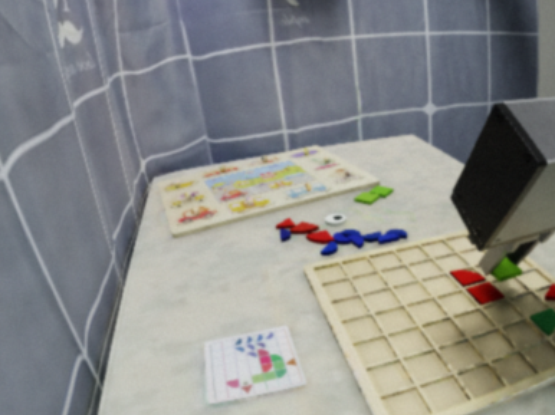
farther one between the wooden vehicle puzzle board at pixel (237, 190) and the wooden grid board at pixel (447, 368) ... the wooden vehicle puzzle board
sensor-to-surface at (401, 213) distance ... 52.7 cm
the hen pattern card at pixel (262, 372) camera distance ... 31.1 cm
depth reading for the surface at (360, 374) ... 29.0 cm
